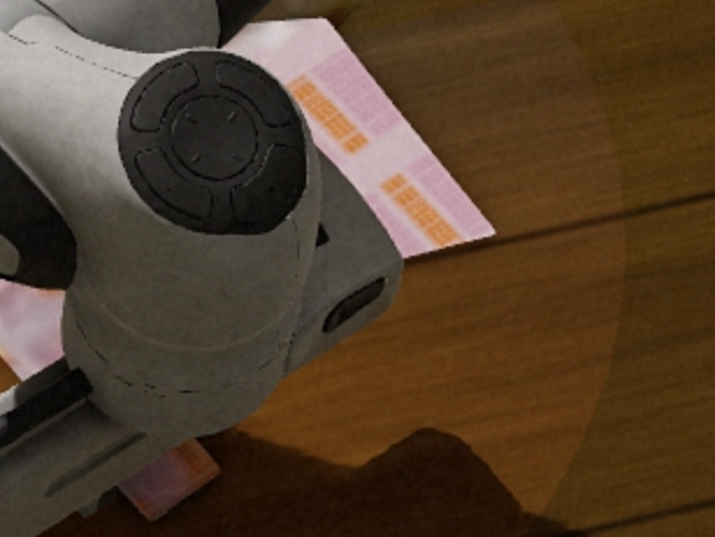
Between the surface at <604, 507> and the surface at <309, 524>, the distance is 0.4 ft.
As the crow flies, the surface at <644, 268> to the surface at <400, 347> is 0.4 ft.
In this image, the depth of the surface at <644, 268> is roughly 8.5 ft.
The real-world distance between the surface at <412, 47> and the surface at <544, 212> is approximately 0.3 ft.
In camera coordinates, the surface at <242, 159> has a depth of 7.4 ft.
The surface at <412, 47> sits 8.7 ft from the camera.
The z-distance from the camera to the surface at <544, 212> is 8.5 ft.
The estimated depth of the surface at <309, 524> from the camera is 8.3 ft.
